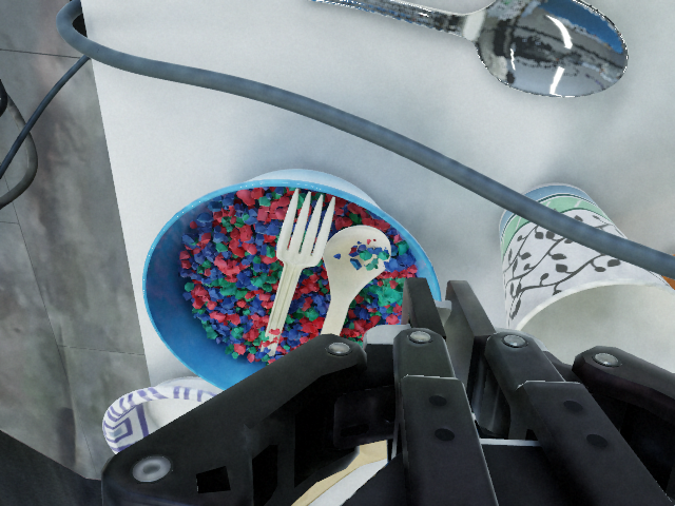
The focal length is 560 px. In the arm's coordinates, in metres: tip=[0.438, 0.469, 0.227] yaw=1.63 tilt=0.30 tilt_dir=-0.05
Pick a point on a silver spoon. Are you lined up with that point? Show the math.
Silver spoon: at (526, 30)
Where the gripper would land: (410, 94)
Offset right in the image ~ 0.055 m
Offset up in the image ~ 0.039 m
Image right, in the arm's axes = (cos(yaw), sin(yaw)) = (cos(1.63), sin(1.63)) = (-0.059, 0.998)
Image up, in the arm's axes = (-sin(yaw), cos(yaw)) = (-0.998, -0.059)
Move = offset right * image right + offset up * image up = 0.055 * (-0.059, 0.998) + 0.039 * (-0.998, -0.059) = (-0.042, 0.053) m
New position = tip + move = (0.438, 0.469) + (-0.042, 0.053) = (0.396, 0.522) m
Distance to move = sqrt((-0.042)**2 + 0.053**2) = 0.068 m
Lined up (within 0.02 m)? 0.068 >= 0.02, so no
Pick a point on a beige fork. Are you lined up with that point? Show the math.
Beige fork: at (289, 284)
Where the gripper would land: (410, 94)
Offset right in the image ~ -0.062 m
Offset up in the image ~ -0.100 m
Image right, in the arm's axes = (cos(yaw), sin(yaw)) = (cos(1.63), sin(1.63)) = (-0.059, 0.998)
Image up, in the arm's axes = (-sin(yaw), cos(yaw)) = (-0.998, -0.059)
Move = offset right * image right + offset up * image up = -0.062 * (-0.059, 0.998) + (-0.100) * (-0.998, -0.059) = (0.103, -0.056) m
New position = tip + move = (0.438, 0.469) + (0.103, -0.056) = (0.541, 0.413) m
Distance to move = sqrt(0.103**2 + (-0.056)**2) = 0.117 m
Lined up (within 0.02 m)? 0.117 >= 0.02, so no
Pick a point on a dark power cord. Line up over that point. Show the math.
Dark power cord: at (659, 261)
Where the gripper would land: (410, 94)
Offset right in the image ~ 0.088 m
Offset up in the image ~ -0.006 m
Image right, in the arm's axes = (cos(yaw), sin(yaw)) = (cos(1.63), sin(1.63)) = (-0.059, 0.998)
Image up, in the arm's axes = (-sin(yaw), cos(yaw)) = (-0.998, -0.059)
Move = offset right * image right + offset up * image up = 0.088 * (-0.059, 0.998) + (-0.006) * (-0.998, -0.059) = (0.001, 0.088) m
New position = tip + move = (0.438, 0.469) + (0.001, 0.088) = (0.439, 0.557) m
Distance to move = sqrt(0.001**2 + 0.088**2) = 0.088 m
Lined up to begin with (within 0.02 m)? 0.088 >= 0.02, so no
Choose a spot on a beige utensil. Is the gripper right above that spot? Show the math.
Beige utensil: at (340, 276)
Where the gripper would land: (410, 94)
Offset right in the image ~ -0.033 m
Offset up in the image ~ -0.100 m
Image right, in the arm's axes = (cos(yaw), sin(yaw)) = (cos(1.63), sin(1.63)) = (-0.059, 0.998)
Image up, in the arm's axes = (-sin(yaw), cos(yaw)) = (-0.998, -0.059)
Move = offset right * image right + offset up * image up = -0.033 * (-0.059, 0.998) + (-0.100) * (-0.998, -0.059) = (0.102, -0.027) m
New position = tip + move = (0.438, 0.469) + (0.102, -0.027) = (0.540, 0.442) m
Distance to move = sqrt(0.102**2 + (-0.027)**2) = 0.106 m
Lined up (within 0.02 m)? 0.106 >= 0.02, so no
